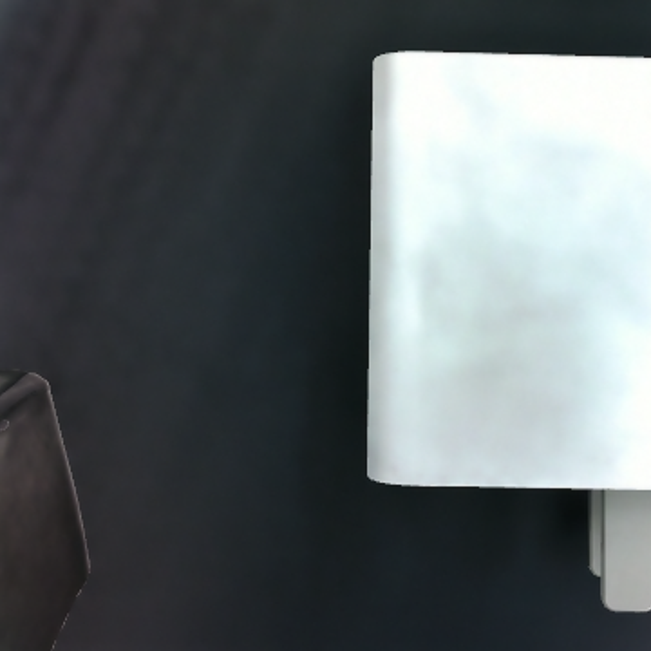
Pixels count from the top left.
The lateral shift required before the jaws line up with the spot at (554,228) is 0.008 meters to the right.
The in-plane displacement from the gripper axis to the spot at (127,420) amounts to 0.050 meters to the left and 0.031 meters down.
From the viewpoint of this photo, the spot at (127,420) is 0.170 meters away.
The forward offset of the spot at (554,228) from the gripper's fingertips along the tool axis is 0.040 meters.
